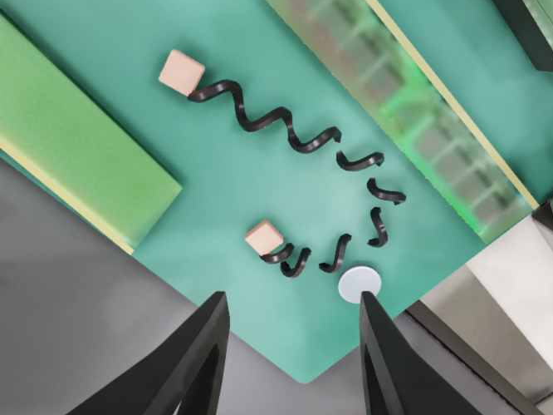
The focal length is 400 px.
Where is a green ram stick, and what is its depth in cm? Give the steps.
Pixel: (445, 139)
Edges: (372, 119), (430, 67)
Apparent span = √((430 − 372)² + (119 − 67)²) = 78 px
Real span ≈ 2.8 cm
Distance from the camera = focal length × real span ÷ apparent span = 400 × 2.8 ÷ 78 = 14.4 cm
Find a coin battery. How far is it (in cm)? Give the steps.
Pixel: (360, 278)
Edges: (338, 292), (378, 273)
Apparent span = √((378 − 338)² + (292 − 273)²) = 44 px
Real span ≈ 2.0 cm
Distance from the camera = focal length × real span ÷ apparent span = 400 × 2.0 ÷ 44 = 18.2 cm
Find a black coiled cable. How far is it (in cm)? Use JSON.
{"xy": [185, 76], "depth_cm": 13.8}
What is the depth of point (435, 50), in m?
0.150
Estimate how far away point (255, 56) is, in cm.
14.4
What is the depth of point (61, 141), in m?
0.145
